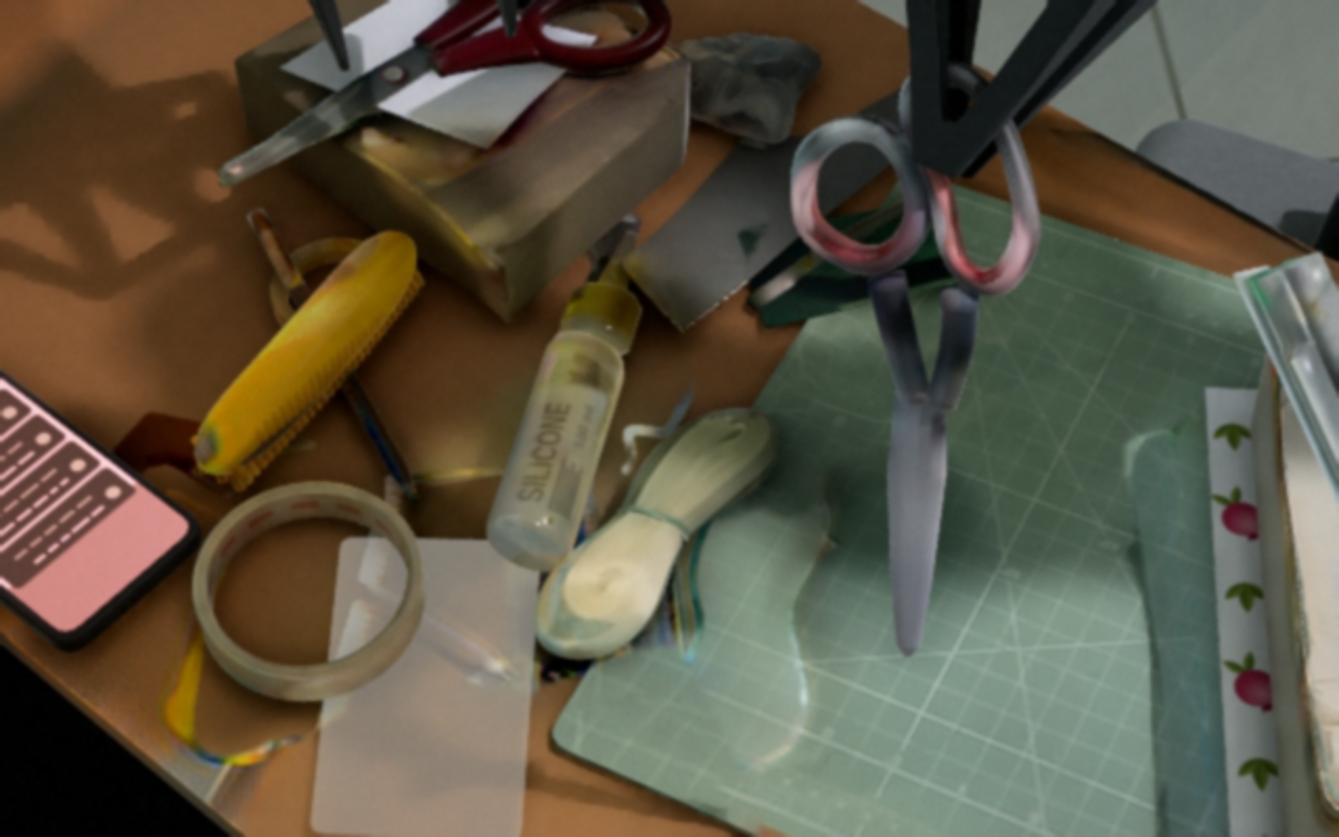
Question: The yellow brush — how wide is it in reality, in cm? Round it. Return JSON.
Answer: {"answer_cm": 3}

